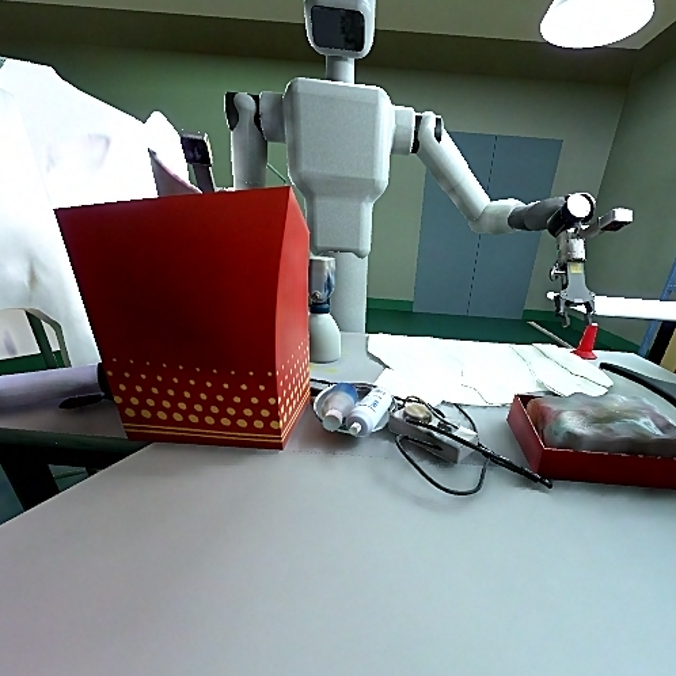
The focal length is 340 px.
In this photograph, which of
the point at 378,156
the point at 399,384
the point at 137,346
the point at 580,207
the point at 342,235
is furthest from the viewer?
the point at 342,235

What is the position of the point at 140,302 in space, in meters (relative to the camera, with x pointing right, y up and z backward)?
(-0.201, 0.029, -0.411)

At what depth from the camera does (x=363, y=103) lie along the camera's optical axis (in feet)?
3.006

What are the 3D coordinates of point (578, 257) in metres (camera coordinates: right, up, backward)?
(0.558, 0.179, -0.749)

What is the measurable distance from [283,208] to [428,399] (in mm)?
358

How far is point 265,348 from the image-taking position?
1.288 ft

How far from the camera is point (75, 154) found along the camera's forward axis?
100.1cm

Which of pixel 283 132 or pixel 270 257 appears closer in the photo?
pixel 270 257

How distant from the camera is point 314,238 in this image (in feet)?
3.343

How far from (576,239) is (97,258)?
0.880 m

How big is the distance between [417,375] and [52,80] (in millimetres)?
1028

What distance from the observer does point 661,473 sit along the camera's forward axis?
33.1 cm

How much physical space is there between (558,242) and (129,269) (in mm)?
849

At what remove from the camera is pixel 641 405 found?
1.320 feet

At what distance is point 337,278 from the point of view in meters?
1.034

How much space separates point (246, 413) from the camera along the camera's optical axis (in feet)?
1.364

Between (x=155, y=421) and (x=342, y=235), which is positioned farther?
(x=342, y=235)
